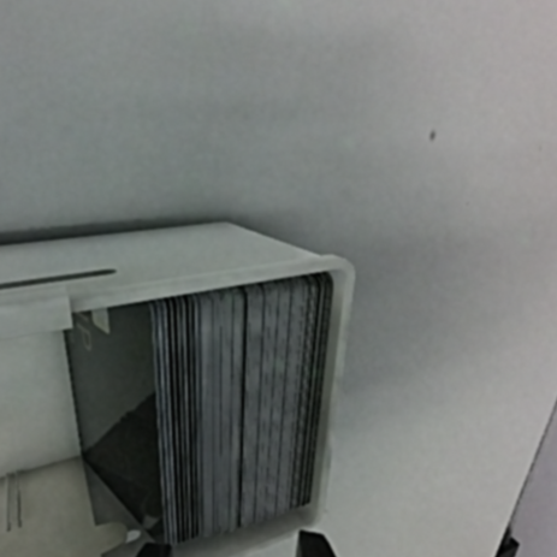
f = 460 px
Is the distance from the camera to the surface at (65,385) greater than the distance to the grey plastic card at (165,470)?
Answer: yes
Of the two, the surface at (189,355) and the dark card at (123,461), which one is farther back?
Answer: the dark card at (123,461)
i need the depth for the surface at (333,126)
(Unit: centimeters)
Answer: about 17.5 cm
Give me the direct distance from the dark card at (123,461) to the surface at (333,126). (Unit: centimeters)
Answer: about 13.9 cm
